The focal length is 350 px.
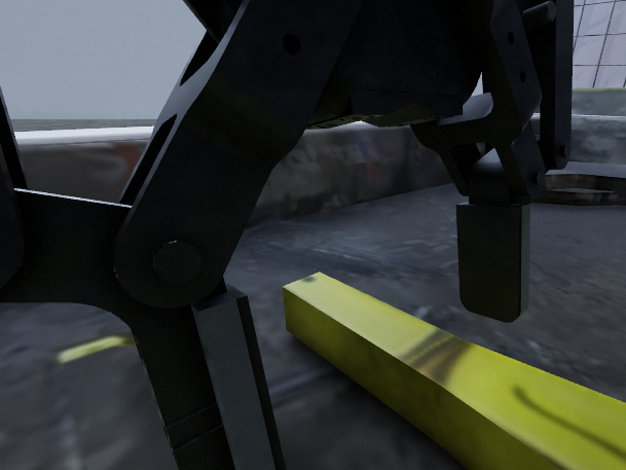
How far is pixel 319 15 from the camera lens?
48 millimetres

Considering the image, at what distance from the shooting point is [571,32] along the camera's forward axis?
92 millimetres

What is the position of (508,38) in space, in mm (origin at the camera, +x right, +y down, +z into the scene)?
(44, -43, 71)

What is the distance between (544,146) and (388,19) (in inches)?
2.73

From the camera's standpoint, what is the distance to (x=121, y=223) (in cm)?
4.9

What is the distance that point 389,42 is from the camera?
2.40 inches

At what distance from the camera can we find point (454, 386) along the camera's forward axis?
0.279 ft

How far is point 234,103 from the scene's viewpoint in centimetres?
4.5

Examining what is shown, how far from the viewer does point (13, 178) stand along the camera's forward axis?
0.06m

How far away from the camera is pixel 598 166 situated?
0.35 metres

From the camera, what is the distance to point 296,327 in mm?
143

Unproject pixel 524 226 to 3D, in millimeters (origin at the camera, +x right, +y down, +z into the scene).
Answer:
(63, -2, 91)

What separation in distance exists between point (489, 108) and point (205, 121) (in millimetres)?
70

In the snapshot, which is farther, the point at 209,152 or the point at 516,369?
the point at 516,369

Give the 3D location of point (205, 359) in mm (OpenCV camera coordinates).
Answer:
(-14, 19, 55)

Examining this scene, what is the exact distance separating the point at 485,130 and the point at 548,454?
0.08m

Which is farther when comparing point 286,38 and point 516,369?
point 516,369

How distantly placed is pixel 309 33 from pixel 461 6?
0.04 metres

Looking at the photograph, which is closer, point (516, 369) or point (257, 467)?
point (257, 467)

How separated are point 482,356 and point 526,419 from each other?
23mm

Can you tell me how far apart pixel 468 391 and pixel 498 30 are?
3.35 inches
